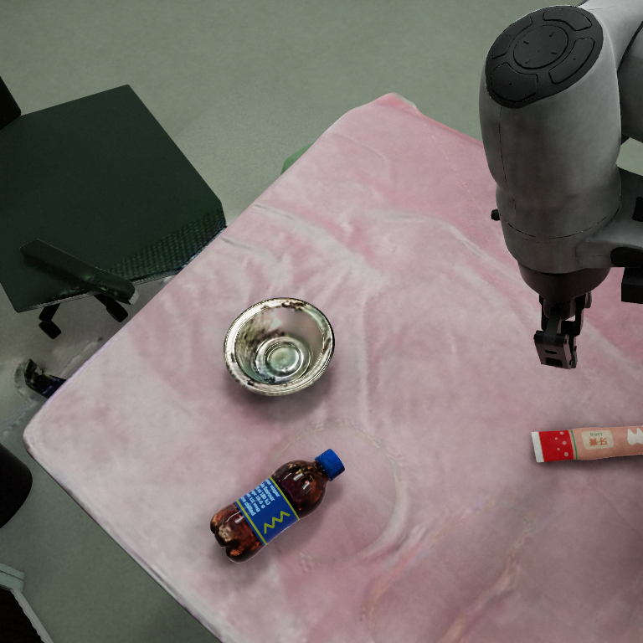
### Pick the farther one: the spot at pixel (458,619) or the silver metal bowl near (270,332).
the silver metal bowl near (270,332)

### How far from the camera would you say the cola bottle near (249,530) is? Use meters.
0.671 m

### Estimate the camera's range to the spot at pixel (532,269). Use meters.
0.529 m

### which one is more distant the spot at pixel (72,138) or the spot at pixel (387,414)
the spot at pixel (72,138)

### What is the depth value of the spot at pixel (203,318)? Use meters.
0.871 m

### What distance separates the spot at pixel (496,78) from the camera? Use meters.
0.413 m

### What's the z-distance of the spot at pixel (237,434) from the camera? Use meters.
0.783 m

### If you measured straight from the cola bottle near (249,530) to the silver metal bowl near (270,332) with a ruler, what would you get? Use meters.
0.258 m

